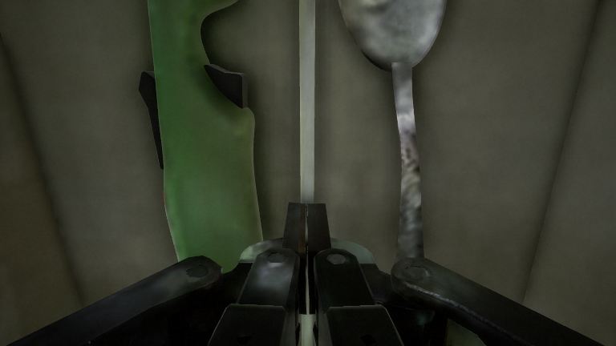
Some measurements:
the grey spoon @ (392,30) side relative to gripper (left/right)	Right
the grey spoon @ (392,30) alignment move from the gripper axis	1.3 inches right; 3.0 inches up
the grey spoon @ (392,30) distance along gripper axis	0.8 inches
